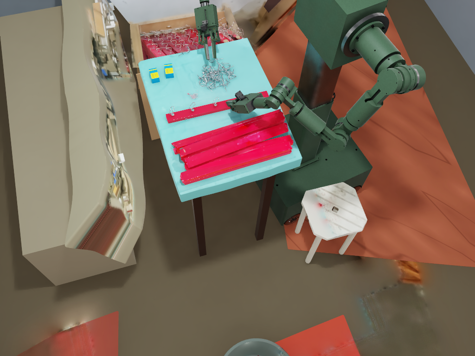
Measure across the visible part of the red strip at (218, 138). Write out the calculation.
Physical span ~ 46.8 cm
Edge pixels: (179, 153), (283, 116)
Span in the image = sqrt((283 - 179)**2 + (153 - 116)**2) = 110 px
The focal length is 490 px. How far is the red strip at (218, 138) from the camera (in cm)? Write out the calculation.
Distance = focal length * physical span / span in the image = 490 * 46.8 / 110 = 208.5 cm
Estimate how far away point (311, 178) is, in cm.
274.7
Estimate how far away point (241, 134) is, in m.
2.012
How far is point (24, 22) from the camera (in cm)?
299.5
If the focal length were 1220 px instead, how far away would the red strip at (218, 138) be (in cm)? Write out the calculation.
Distance = focal length * physical span / span in the image = 1220 * 46.8 / 110 = 519.1 cm
